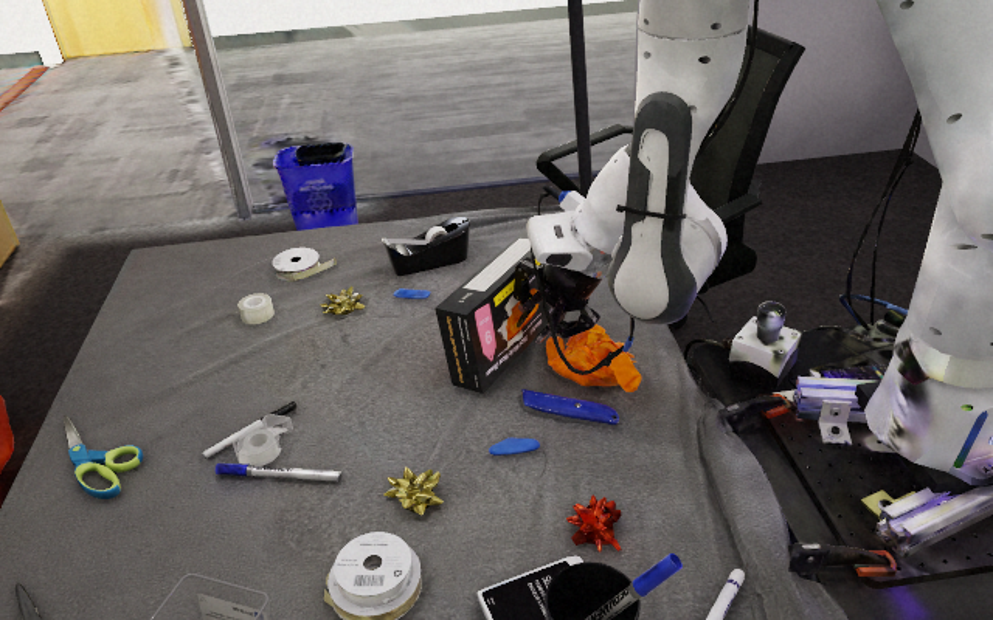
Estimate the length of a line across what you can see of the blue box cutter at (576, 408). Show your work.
Actual size ≈ 13.0 cm
Edges: (523, 399), (617, 415)
Size in the image = √((617 − 523)² + (415 − 399)²) = 95 px
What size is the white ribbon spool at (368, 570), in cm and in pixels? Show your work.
Actual size ≈ 7.9 cm
Edges: (337, 579), (411, 559)
Size in the image = √((411 − 337)² + (579 − 559)²) = 77 px
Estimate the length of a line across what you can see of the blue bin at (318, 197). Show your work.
Actual size ≈ 23.6 cm
Edges: (284, 189), (353, 182)
Size in the image = √((353 − 284)² + (189 − 182)²) = 69 px
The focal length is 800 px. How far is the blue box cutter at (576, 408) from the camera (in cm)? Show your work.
Distance from the camera = focal length × actual size / size in the image = 800 × 13.0 / 95 = 109.5 cm
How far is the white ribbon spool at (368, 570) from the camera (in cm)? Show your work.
Distance from the camera = focal length × actual size / size in the image = 800 × 7.9 / 77 = 82.1 cm
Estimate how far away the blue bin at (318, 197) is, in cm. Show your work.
Distance from the camera = focal length × actual size / size in the image = 800 × 23.6 / 69 = 273.6 cm
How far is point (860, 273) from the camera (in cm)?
264.8
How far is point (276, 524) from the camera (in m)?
0.950
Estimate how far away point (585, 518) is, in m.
0.907
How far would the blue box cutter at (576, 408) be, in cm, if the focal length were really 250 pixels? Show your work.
Distance from the camera = focal length × actual size / size in the image = 250 × 13.0 / 95 = 34.2 cm
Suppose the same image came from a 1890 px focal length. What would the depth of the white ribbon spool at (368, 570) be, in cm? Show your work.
Distance from the camera = focal length × actual size / size in the image = 1890 × 7.9 / 77 = 193.9 cm
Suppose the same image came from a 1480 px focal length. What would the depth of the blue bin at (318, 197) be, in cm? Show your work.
Distance from the camera = focal length × actual size / size in the image = 1480 × 23.6 / 69 = 506.2 cm
